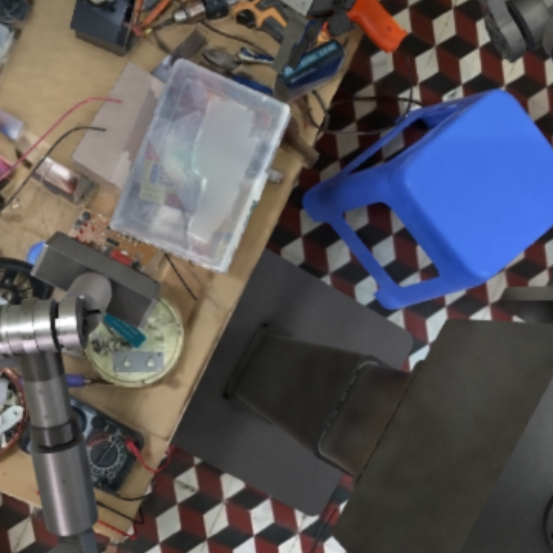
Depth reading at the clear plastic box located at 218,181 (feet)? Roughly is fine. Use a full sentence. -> The distance from the camera to the clear plastic box located at 218,181 is 4 feet.
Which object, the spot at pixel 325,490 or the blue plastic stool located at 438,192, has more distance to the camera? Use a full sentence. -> Seen from the camera, of the spot at pixel 325,490 and the blue plastic stool located at 438,192 the further one is the spot at pixel 325,490.
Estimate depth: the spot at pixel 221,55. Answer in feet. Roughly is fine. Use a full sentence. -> The estimated depth of the spot at pixel 221,55 from the camera is 4 feet.
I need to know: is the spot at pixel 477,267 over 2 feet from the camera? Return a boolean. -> True
